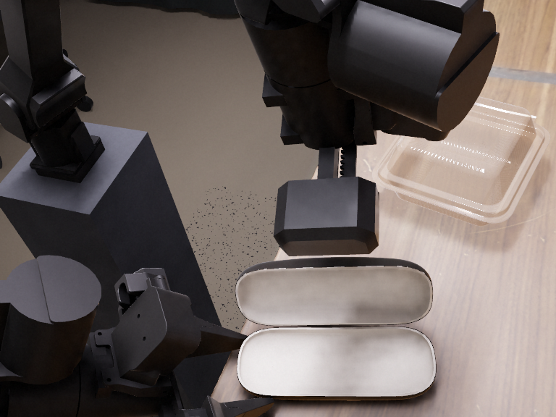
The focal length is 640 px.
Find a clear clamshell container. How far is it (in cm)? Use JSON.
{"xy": [505, 135], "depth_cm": 59.8}
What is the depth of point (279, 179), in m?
1.94
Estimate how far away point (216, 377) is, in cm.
115.7
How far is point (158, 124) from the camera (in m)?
2.19
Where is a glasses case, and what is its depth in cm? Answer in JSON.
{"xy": [288, 364], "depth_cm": 54.9}
